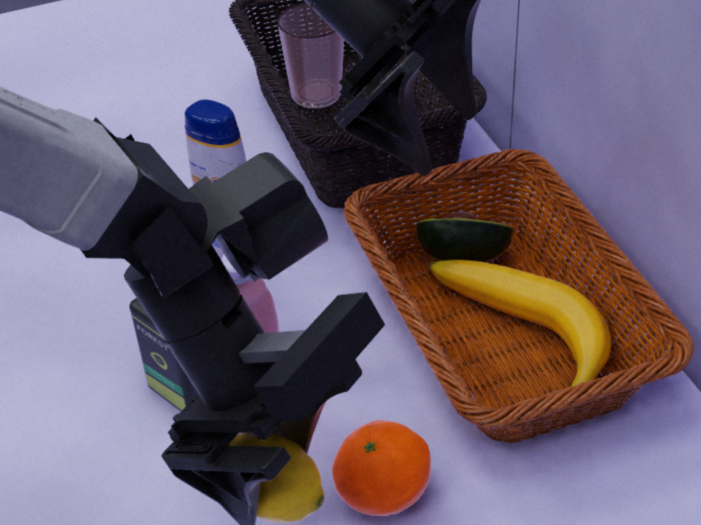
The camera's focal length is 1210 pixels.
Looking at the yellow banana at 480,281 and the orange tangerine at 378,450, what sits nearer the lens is the orange tangerine.
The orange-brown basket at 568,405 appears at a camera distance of eight hundred ninety-two millimetres.
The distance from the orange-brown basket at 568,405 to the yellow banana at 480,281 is one hundred seventy-seven millimetres.
